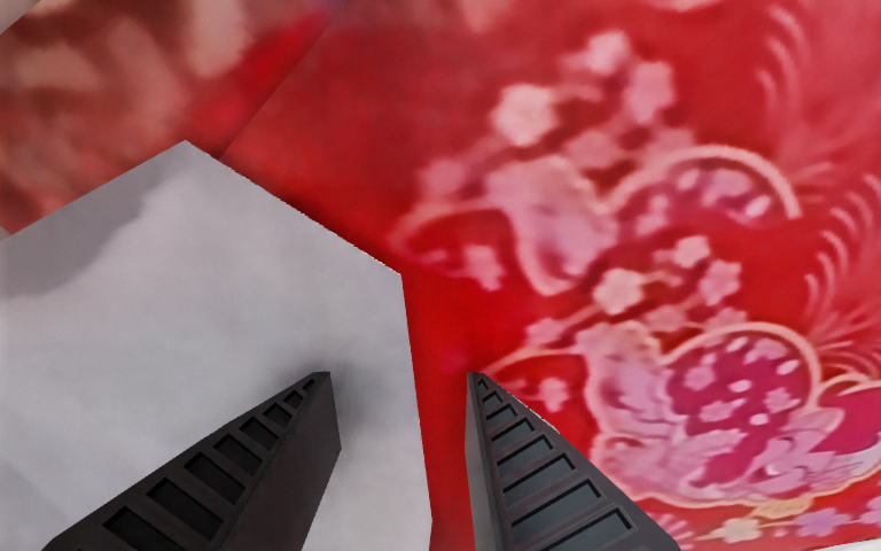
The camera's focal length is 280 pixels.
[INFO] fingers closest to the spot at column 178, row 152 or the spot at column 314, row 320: spot at column 314, row 320
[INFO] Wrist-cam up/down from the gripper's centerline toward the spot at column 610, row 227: up
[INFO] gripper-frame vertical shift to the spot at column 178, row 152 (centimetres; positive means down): -6.7
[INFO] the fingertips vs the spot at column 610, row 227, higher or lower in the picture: lower
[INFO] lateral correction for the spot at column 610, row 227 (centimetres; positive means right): +5.8
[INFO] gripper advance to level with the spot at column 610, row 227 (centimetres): 1.6
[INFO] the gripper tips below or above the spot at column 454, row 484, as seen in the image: above
